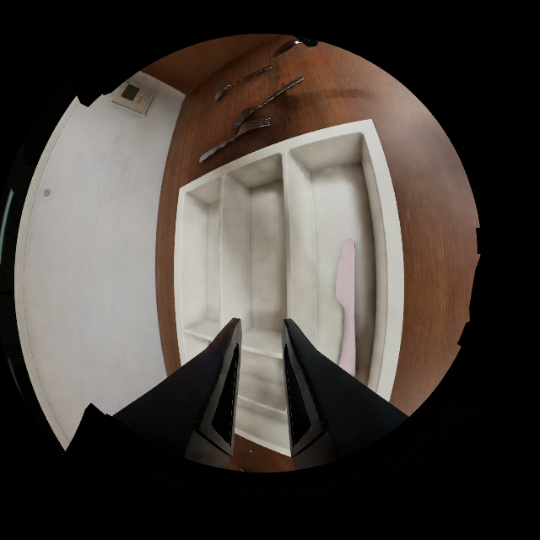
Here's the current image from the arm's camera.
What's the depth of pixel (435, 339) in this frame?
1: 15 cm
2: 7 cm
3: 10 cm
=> 1: 15 cm
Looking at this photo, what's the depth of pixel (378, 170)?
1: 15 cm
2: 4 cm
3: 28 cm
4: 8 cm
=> 1: 15 cm
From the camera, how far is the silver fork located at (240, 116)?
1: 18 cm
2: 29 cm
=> 2: 29 cm
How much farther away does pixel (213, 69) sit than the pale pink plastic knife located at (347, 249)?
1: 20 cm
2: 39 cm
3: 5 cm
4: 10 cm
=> 1: 20 cm
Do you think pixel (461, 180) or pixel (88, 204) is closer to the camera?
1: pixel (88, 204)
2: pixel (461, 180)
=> 2: pixel (461, 180)
